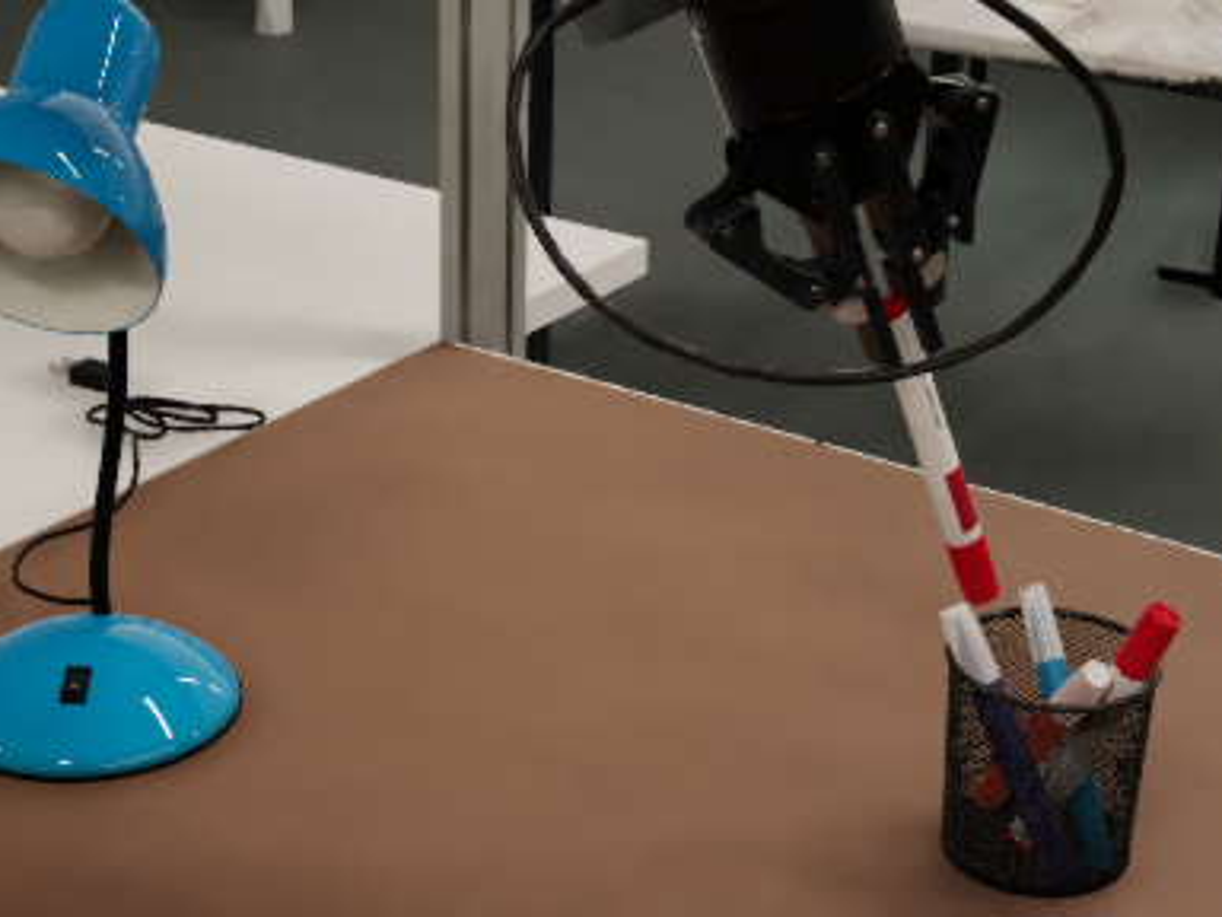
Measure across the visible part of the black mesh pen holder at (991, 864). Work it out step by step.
Actual size ≈ 8.4 cm
Edges: (945, 740), (1142, 774)
Size in pixels = √((1142 − 945)² + (774 − 740)²) = 200 px
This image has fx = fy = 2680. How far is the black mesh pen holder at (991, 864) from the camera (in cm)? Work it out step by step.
Distance = focal length × actual size / size in pixels = 2680 × 8.4 / 200 = 112.6 cm
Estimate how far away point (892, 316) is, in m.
1.064
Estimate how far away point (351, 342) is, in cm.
172.5
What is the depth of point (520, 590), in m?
1.387
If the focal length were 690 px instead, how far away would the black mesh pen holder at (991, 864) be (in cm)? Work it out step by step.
Distance = focal length × actual size / size in pixels = 690 × 8.4 / 200 = 29.0 cm
